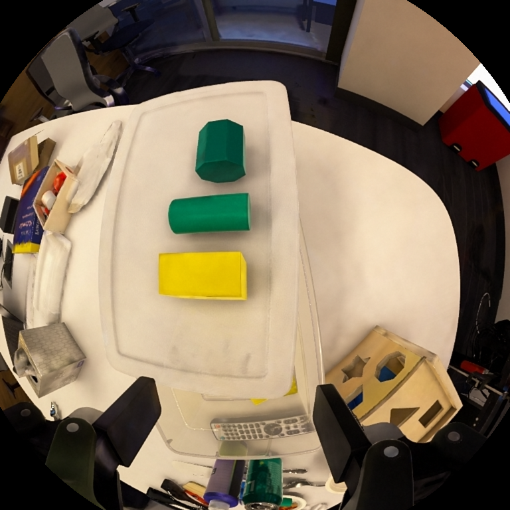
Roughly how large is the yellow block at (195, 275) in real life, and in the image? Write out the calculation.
Real size ≈ 6.3 cm
Endpoints: (158, 275), (246, 275)
Size in the image = 246 − 158 = 88 px
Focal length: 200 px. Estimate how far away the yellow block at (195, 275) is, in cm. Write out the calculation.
Depth = focal length × real size / size in the image = 200 × 6.3 / 88 = 14.3 cm
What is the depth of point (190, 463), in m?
0.265
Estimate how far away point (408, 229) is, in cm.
27.4
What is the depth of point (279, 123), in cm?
16.8
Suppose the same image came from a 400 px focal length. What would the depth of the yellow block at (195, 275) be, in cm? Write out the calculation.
Depth = focal length × real size / size in the image = 400 × 6.3 / 88 = 28.6 cm
